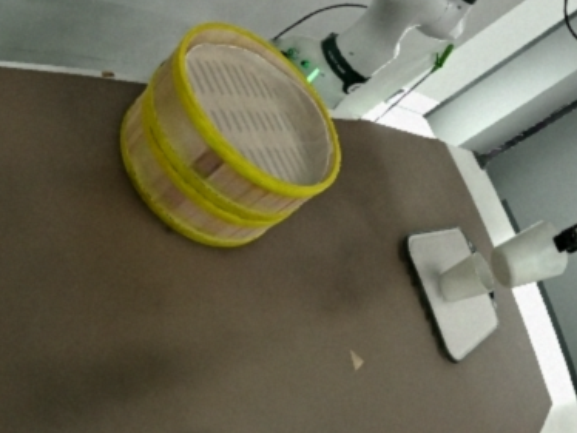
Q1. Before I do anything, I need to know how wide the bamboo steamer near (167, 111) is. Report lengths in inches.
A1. 7.7

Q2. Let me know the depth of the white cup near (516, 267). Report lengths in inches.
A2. 20.1

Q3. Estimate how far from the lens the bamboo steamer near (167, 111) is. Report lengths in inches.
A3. 16.8

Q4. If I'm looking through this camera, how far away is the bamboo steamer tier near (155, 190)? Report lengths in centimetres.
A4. 46.5

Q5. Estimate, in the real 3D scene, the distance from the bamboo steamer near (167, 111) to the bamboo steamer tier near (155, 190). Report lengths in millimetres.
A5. 83

